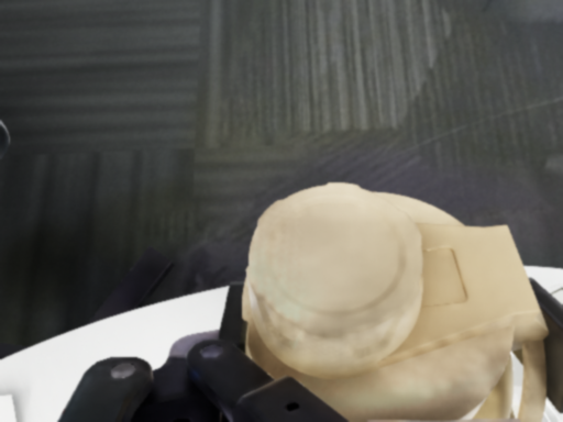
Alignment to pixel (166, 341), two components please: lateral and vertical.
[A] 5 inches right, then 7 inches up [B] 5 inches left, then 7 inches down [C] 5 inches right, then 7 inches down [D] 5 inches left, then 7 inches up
B

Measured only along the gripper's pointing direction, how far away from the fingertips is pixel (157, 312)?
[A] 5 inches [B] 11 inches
B

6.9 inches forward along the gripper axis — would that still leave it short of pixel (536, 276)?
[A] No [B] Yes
B

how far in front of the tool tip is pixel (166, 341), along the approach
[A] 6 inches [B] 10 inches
B

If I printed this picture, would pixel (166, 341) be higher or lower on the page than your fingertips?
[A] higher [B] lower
B

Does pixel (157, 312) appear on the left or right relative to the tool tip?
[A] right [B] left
B

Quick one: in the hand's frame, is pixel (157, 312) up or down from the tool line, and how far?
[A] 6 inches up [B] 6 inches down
B

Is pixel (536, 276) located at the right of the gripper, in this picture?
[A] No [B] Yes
B

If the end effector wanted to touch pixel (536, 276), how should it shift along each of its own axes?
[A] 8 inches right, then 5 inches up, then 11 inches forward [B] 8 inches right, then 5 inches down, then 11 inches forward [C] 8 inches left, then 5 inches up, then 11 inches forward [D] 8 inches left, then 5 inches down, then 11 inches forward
B

